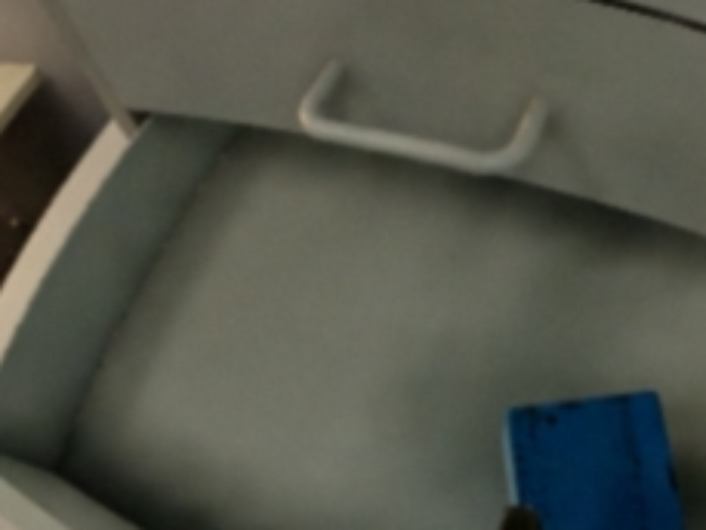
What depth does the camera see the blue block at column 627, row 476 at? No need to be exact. It's roughly 14 centimetres from the lens.
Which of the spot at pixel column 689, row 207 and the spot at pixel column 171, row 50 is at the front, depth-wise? The nearer one is the spot at pixel column 689, row 207.
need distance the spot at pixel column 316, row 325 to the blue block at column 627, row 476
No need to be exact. Approximately 15 centimetres.
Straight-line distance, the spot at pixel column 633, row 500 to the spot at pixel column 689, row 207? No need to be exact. Around 9 centimetres.
